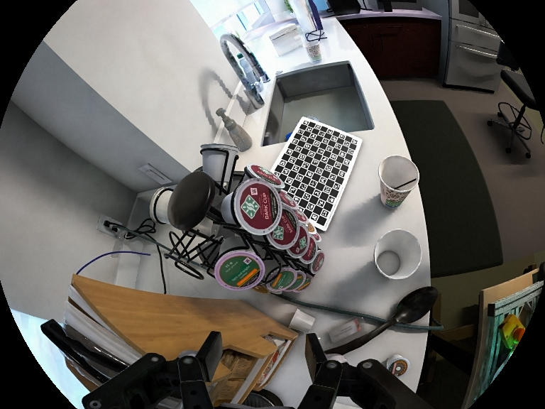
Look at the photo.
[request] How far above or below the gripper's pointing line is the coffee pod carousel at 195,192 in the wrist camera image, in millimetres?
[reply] Up: 121mm.
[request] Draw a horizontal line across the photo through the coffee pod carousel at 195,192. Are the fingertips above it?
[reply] No.
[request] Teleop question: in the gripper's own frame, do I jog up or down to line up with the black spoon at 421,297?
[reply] Down.
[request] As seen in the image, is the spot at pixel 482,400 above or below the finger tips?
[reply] Below.
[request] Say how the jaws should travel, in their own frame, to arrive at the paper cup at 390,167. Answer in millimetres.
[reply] Right: 269mm, up: 213mm, forward: 227mm.
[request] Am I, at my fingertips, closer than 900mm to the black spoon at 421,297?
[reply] Yes.
